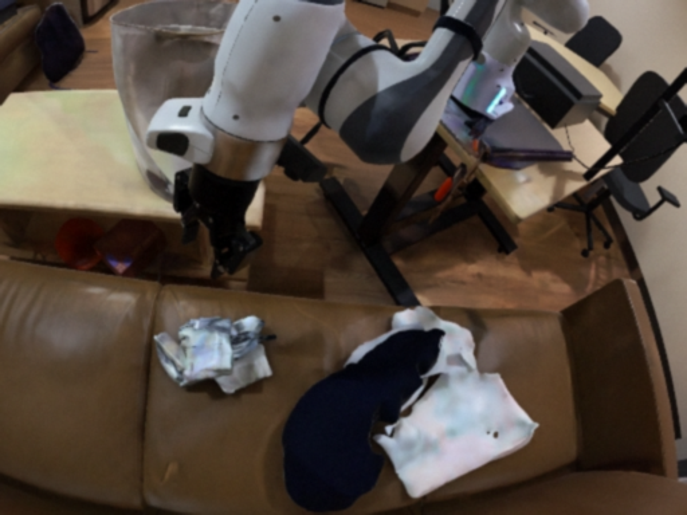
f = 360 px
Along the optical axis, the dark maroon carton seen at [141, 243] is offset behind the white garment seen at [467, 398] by 224 mm.
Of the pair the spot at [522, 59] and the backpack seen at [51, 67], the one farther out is the backpack seen at [51, 67].
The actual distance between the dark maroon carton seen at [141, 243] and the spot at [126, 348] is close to 458 mm.
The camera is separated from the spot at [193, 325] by 607 mm.
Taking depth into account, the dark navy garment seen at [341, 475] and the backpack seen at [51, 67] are 2321 mm apart.
